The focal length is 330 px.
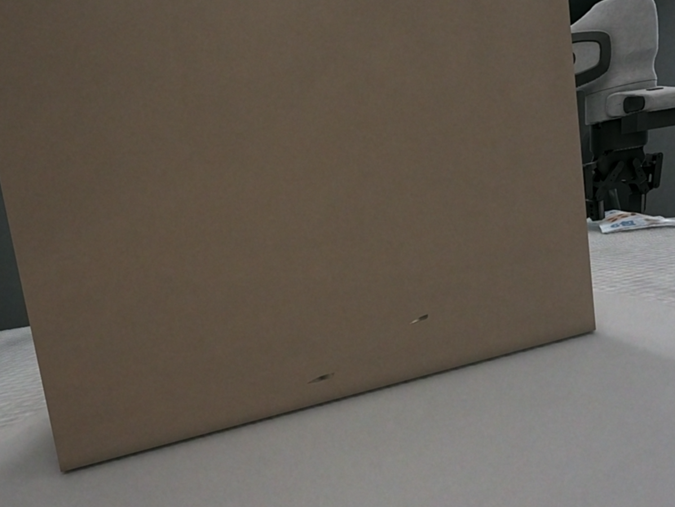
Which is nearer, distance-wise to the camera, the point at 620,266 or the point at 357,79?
the point at 357,79

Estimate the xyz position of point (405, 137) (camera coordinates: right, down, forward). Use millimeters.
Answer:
(32, -55, 155)

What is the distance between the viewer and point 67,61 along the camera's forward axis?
0.124m

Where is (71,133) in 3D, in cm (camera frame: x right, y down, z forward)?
(-10.2, -4.6, 12.5)

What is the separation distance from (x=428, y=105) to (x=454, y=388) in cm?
13.2

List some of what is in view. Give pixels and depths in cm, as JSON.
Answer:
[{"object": "snack packet", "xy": [621, 219], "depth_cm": 53.2}]

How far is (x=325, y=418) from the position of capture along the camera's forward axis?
142 millimetres

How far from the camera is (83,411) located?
131 millimetres

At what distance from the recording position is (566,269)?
17.8 centimetres

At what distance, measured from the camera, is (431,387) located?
6.05 inches

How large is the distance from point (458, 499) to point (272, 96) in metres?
0.158

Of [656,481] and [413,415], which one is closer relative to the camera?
[656,481]

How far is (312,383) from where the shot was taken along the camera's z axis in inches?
5.93

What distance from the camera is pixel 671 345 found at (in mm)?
157

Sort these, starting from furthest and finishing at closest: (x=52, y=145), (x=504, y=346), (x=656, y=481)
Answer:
(x=504, y=346)
(x=52, y=145)
(x=656, y=481)

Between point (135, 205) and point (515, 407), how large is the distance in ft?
0.556

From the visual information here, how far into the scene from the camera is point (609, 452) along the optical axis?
3.99 inches

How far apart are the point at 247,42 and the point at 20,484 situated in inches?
7.85
